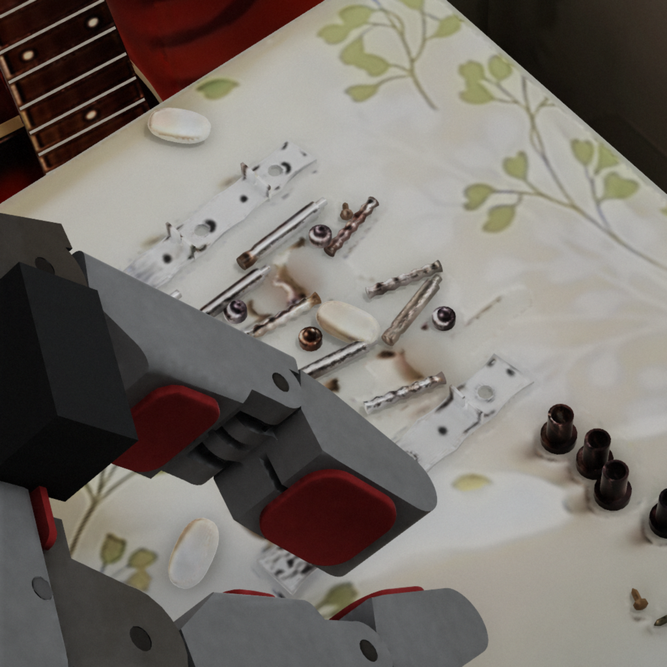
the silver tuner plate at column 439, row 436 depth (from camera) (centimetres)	64.5
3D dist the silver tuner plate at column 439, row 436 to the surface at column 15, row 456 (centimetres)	23.6
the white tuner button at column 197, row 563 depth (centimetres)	62.0
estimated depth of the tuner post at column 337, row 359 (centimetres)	65.8
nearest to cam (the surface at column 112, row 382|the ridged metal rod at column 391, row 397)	surface at column 112, row 382
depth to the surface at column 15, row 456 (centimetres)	43.0
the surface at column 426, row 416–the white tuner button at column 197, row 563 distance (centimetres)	8.5
